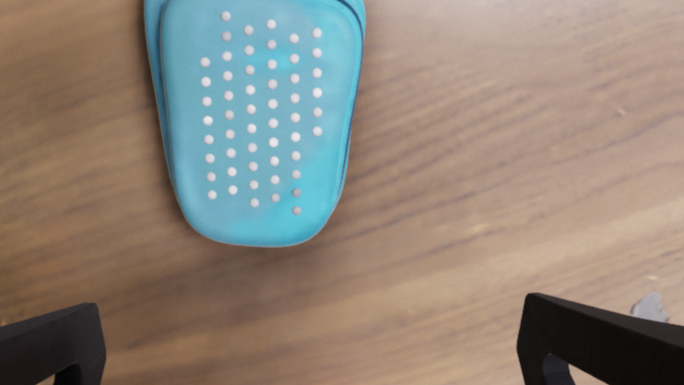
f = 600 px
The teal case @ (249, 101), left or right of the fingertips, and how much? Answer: 17 millimeters left.
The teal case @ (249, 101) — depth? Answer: About 168 millimeters.
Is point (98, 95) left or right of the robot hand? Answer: Left.
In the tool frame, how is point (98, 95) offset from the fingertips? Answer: 71 millimeters left / 33 millimeters up / 86 millimeters forward.
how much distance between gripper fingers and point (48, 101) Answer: About 128 millimeters.
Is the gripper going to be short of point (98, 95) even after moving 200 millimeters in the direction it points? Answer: No.
